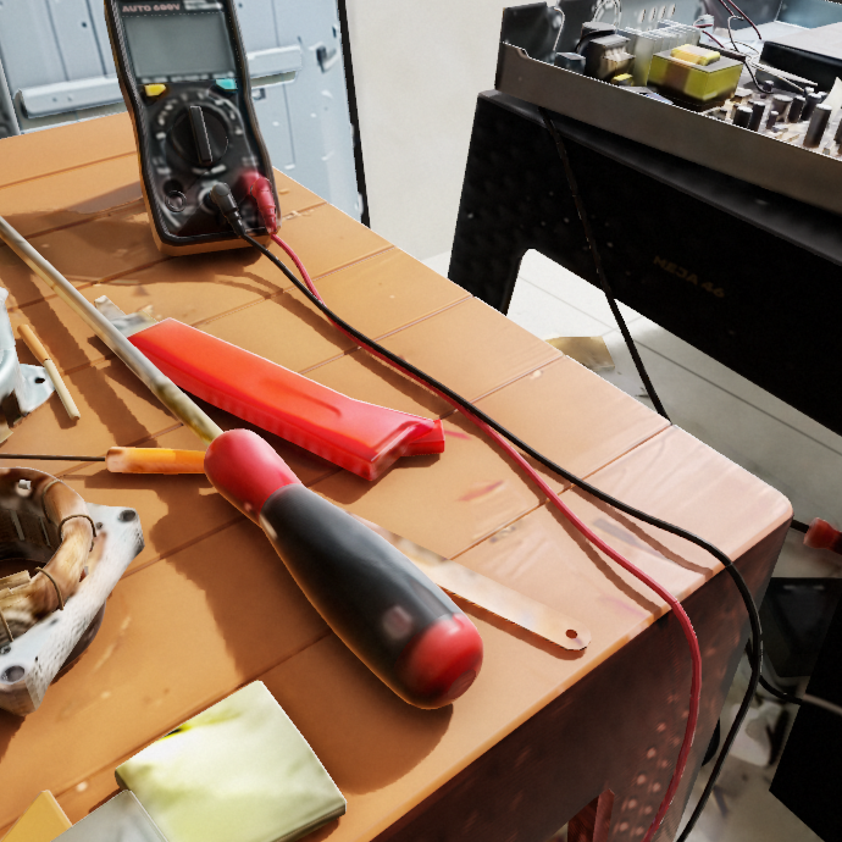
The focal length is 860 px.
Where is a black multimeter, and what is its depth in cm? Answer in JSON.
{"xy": [234, 192], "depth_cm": 41.3}
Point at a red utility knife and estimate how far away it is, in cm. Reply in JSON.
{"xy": [241, 380], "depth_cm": 33.2}
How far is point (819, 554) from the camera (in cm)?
80.2
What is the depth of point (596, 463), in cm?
32.3
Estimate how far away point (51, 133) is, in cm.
51.4
